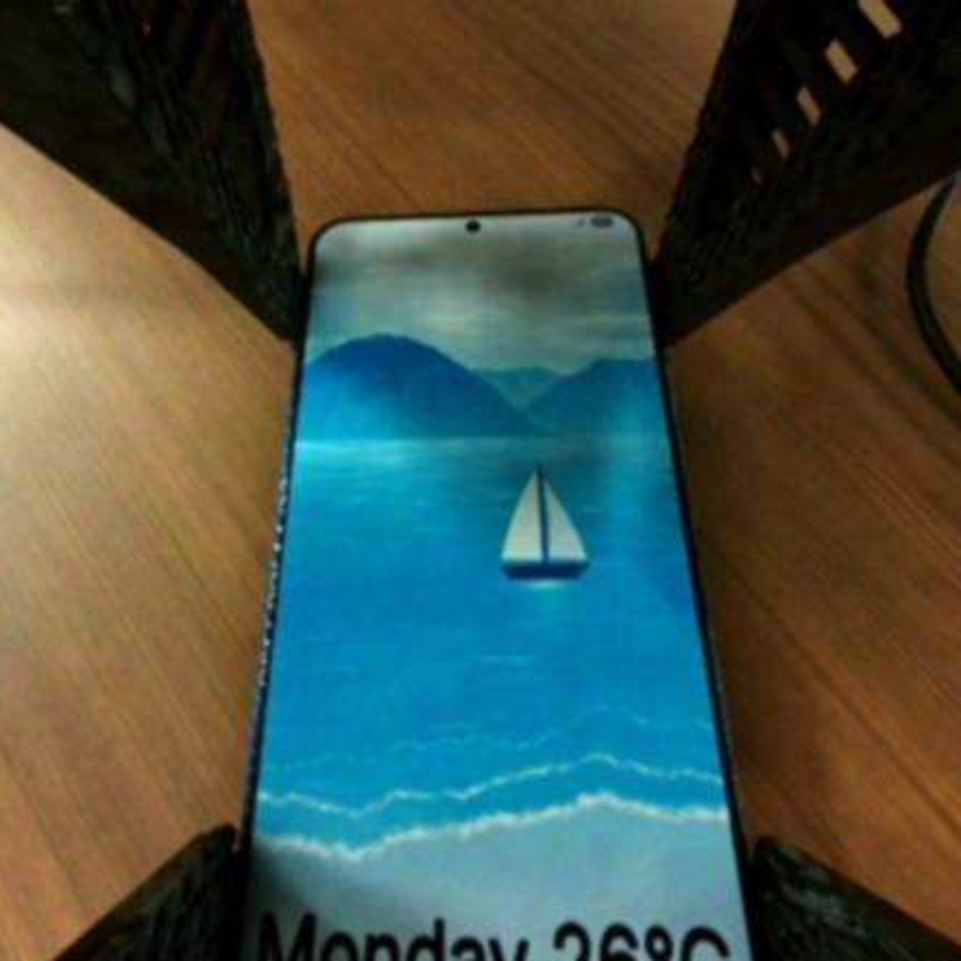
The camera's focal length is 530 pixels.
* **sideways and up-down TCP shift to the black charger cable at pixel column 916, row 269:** Right 116 mm / up 98 mm
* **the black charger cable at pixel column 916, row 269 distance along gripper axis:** 86 mm
